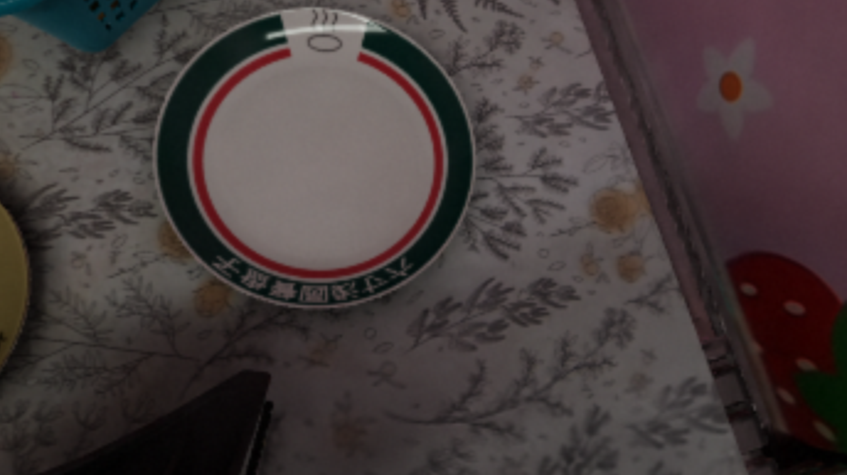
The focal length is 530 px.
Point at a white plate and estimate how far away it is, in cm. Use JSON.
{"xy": [257, 178], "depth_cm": 30.9}
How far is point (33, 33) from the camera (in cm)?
31.3
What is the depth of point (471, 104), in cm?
34.3
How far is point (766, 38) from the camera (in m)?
0.306
